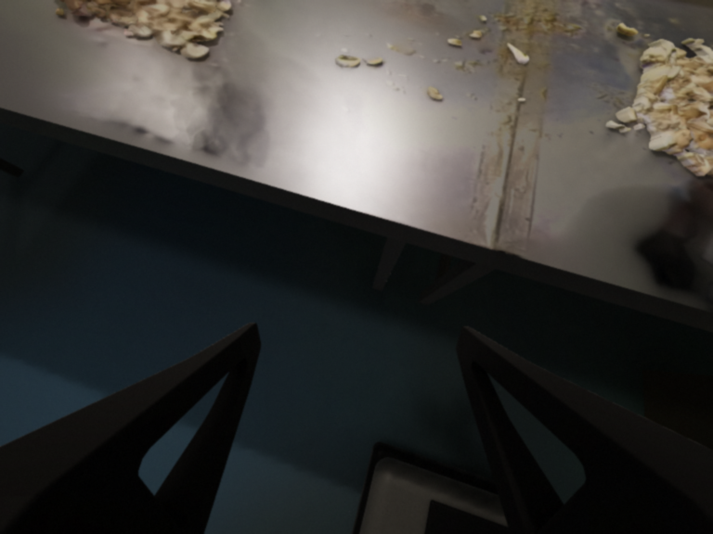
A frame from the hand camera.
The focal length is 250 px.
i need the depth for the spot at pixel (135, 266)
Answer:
approx. 38.9 inches
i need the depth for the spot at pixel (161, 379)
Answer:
approx. 2.6 inches
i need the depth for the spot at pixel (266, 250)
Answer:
approx. 39.8 inches
